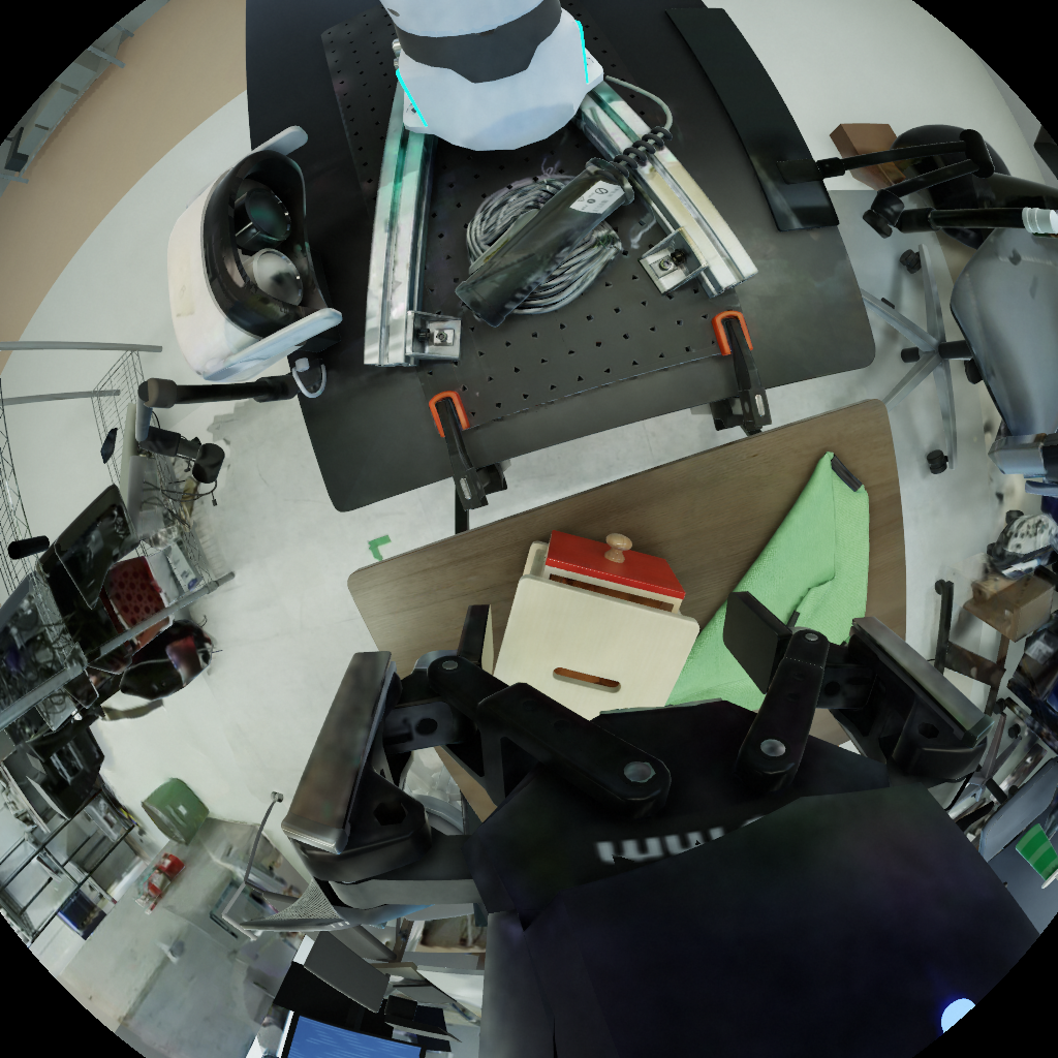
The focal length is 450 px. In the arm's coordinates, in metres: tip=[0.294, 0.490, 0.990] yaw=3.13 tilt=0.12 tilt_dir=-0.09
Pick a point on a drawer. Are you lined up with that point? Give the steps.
Drawer: pixel (593, 565)
Going straight down, the gripper lands at: (580, 441)
Gap right in the image ≈ 0.002 m
Gap up in the image ≈ -0.046 m
Image right, in the arm's axes = (cos(yaw), sin(yaw)) = (cos(3.13), sin(3.13)) = (-1.000, 0.012)
Image up, in the arm's axes = (-sin(yaw), cos(yaw)) = (-0.012, -1.000)
Move = gap right · image right + gap up · image up = 0.002 · (-1.000, 0.012) + (-0.046) · (-0.012, -1.000) = (-0.001, 0.046) m
Goal = tip + move = (0.294, 0.490) + (-0.001, 0.046) = (0.293, 0.536) m
Length of the move = √((-0.001)² + 0.046²) = 0.046 m
Lined up (within 0.02 m)? 0.046 ≥ 0.02, so no
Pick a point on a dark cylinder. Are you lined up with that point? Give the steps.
Dark cylinder: pixel (530, 243)
Going straight down, the gripper lands at: (580, 441)
Gap right in the image ≈ -0.042 m
Gap up in the image ≈ 0.211 m
Image right, in the arm's axes = (cos(yaw), sin(yaw)) = (cos(3.13), sin(3.13)) = (-1.000, 0.012)
Image up, in the arm's axes = (-sin(yaw), cos(yaw)) = (-0.012, -1.000)
Move = gap right · image right + gap up · image up = -0.042 · (-1.000, 0.012) + 0.211 · (-0.012, -1.000) = (0.039, -0.212) m
Goal = tip + move = (0.294, 0.490) + (0.039, -0.212) = (0.333, 0.278) m
Length of the move = √(0.039² + (-0.212)²) = 0.216 m
Lined up (within 0.02 m)? 0.216 ≥ 0.02, so no
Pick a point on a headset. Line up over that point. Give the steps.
Headset: pixel (255, 317)
Going straight down, the gripper lands at: (580, 441)
Gap right in the image ≈ -0.213 m
Gap up in the image ≈ 0.151 m
Image right, in the arm's axes = (cos(yaw), sin(yaw)) = (cos(3.13), sin(3.13)) = (-1.000, 0.012)
Image up, in the arm's axes = (-sin(yaw), cos(yaw)) = (-0.012, -1.000)
Move = gap right · image right + gap up · image up = -0.213 · (-1.000, 0.012) + 0.151 · (-0.012, -1.000) = (0.211, -0.154) m
Goal = tip + move = (0.294, 0.490) + (0.211, -0.154) = (0.505, 0.336) m
Length of the move = √(0.211² + (-0.154)²) = 0.261 m
Lined up before moving (within 0.02 m)? 0.261 ≥ 0.02, so no
